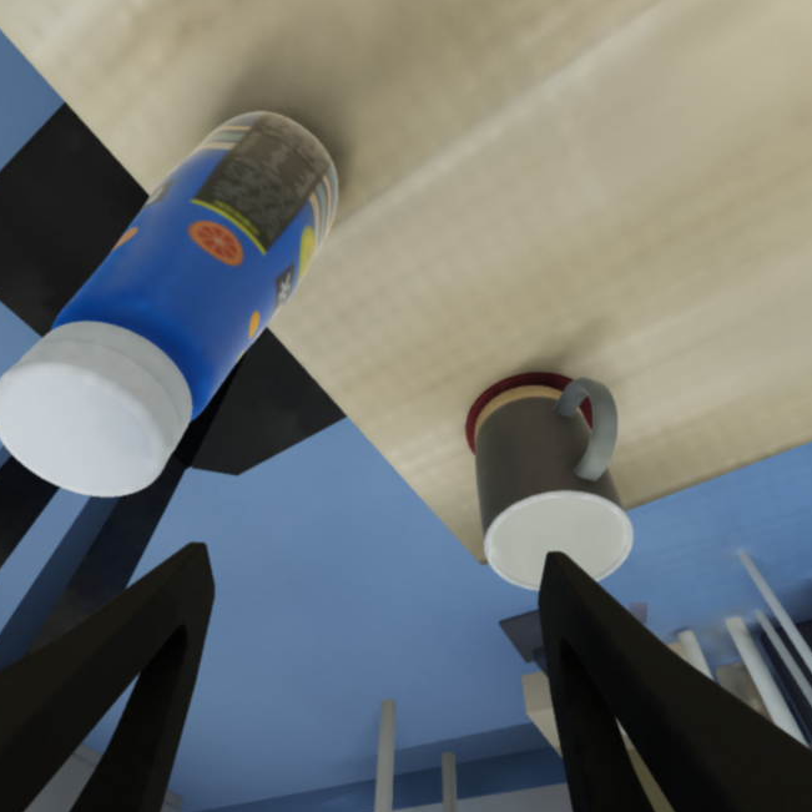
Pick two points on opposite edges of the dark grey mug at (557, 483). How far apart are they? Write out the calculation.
Physical size ≈ 7.4 cm
Opposite edges: (477, 494), (612, 476)
Size in pixels = √((612 − 477)² + (494 − 476)²) = 136 px
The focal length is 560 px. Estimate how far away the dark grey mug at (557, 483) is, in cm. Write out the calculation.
Depth = focal length × physical size ÷ size in pixels = 560 × 7.4 ÷ 136 = 30.5 cm
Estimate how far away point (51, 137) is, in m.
0.752
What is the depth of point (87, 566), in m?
0.466
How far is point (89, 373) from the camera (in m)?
0.121
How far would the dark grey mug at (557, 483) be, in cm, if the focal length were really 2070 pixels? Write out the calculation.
Depth = focal length × physical size ÷ size in pixels = 2070 × 7.4 ÷ 136 = 112.6 cm
